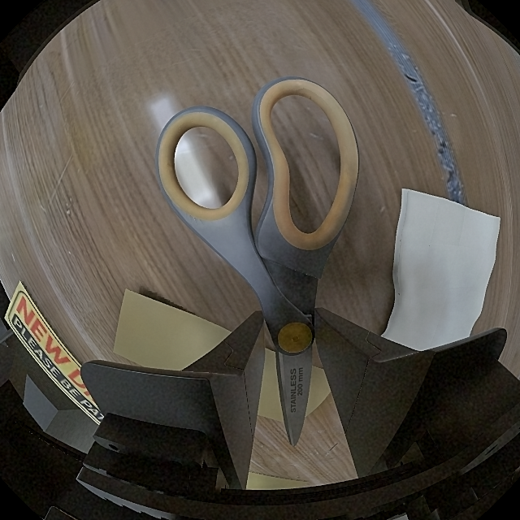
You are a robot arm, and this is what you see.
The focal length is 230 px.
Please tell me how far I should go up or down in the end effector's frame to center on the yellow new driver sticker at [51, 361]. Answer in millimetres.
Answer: down: 114
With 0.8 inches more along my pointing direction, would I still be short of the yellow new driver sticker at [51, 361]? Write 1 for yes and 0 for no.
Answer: 1
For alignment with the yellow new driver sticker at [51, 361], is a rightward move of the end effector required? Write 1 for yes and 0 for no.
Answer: 0
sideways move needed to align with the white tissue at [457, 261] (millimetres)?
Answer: right: 161
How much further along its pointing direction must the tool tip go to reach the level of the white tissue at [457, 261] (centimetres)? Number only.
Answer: 5.5
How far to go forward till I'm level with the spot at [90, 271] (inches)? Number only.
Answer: 1.9
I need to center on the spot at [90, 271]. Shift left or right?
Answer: left
